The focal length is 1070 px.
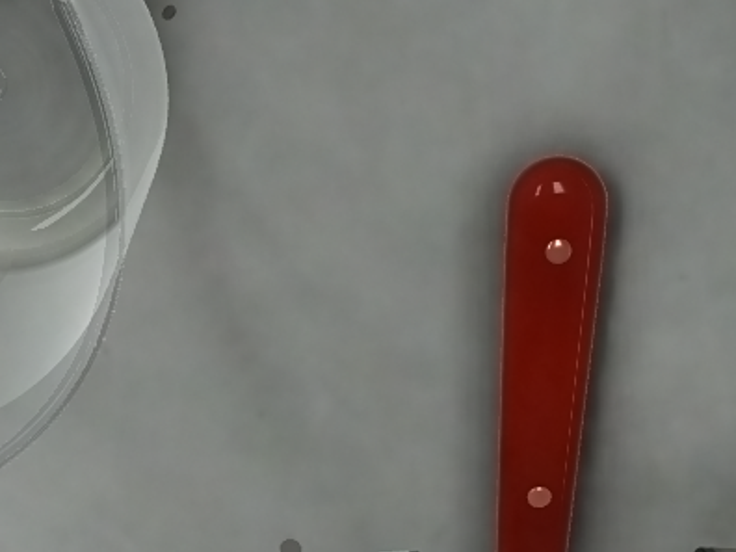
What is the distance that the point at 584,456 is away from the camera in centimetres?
21.5

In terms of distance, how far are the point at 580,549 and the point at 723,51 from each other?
101mm

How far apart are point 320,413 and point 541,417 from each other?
1.71 inches

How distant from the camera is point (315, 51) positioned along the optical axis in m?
0.19

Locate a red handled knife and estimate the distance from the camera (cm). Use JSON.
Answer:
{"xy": [551, 315], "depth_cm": 19.5}

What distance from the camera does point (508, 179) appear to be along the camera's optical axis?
0.654 ft

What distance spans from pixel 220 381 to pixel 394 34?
7.3 centimetres

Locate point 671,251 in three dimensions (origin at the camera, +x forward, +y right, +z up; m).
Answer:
(0.203, 0.057, 0.004)

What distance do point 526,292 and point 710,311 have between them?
0.04m

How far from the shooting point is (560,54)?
0.19m

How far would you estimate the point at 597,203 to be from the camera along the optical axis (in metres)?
0.19

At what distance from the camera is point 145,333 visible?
0.21 metres

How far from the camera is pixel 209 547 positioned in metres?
0.22

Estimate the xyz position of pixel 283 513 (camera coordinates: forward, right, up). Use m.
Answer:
(0.218, -0.017, -0.049)

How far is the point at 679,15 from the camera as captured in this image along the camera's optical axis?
7.55 inches
